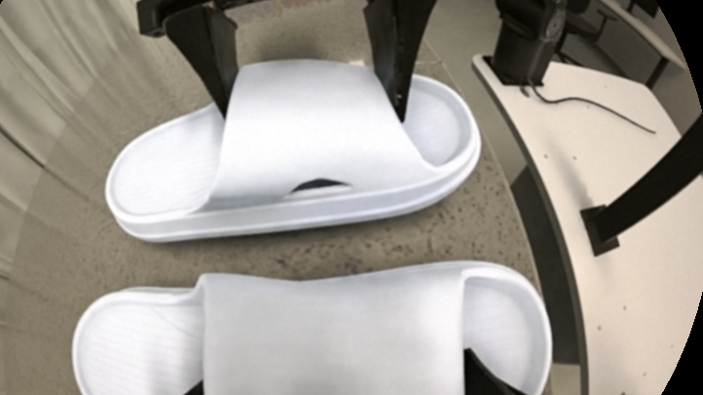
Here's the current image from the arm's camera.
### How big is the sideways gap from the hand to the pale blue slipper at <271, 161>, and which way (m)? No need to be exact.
left: 0.03 m

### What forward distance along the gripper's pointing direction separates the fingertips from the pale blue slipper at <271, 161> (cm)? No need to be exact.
3 cm

